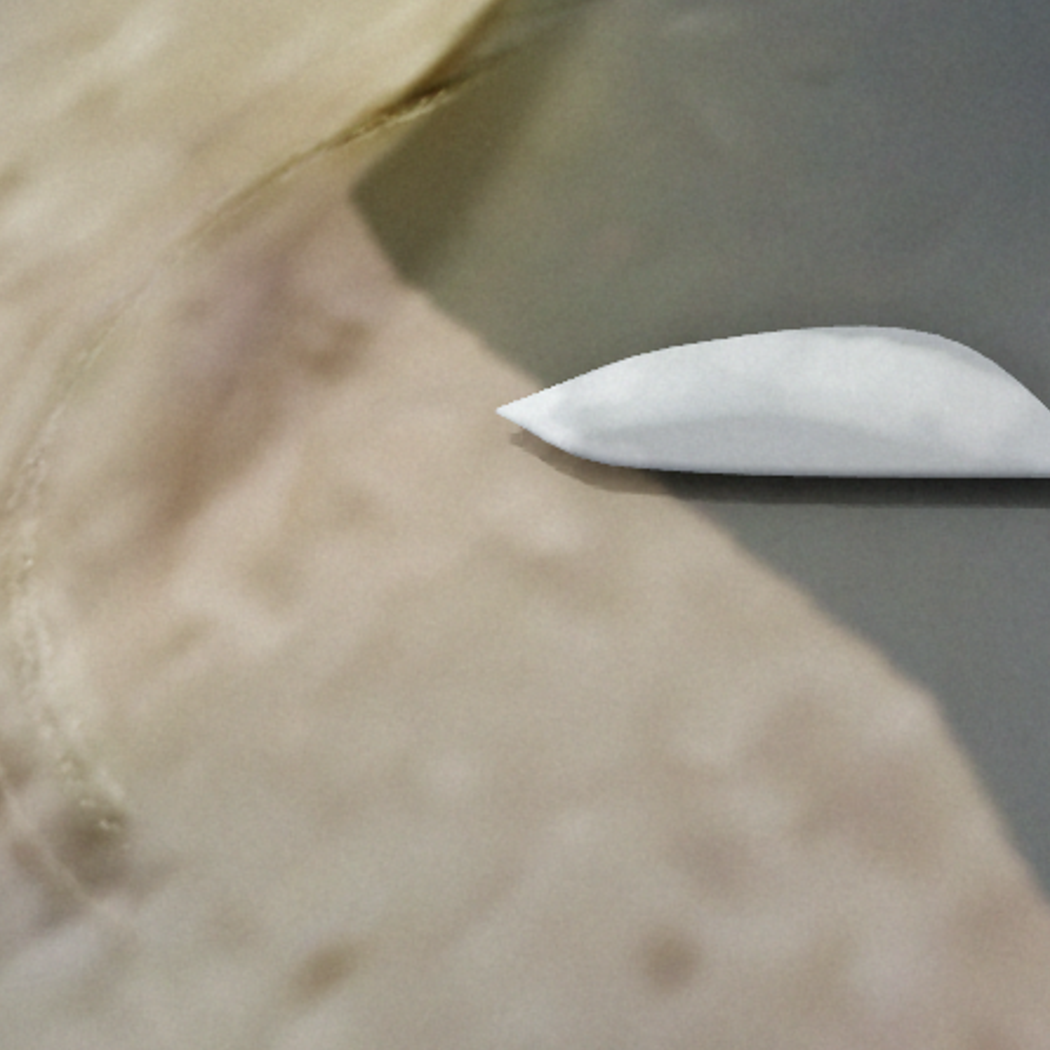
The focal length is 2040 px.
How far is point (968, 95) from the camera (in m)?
0.171
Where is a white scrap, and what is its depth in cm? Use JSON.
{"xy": [895, 422], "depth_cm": 15.4}
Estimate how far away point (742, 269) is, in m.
0.170
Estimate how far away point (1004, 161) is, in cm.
16.6
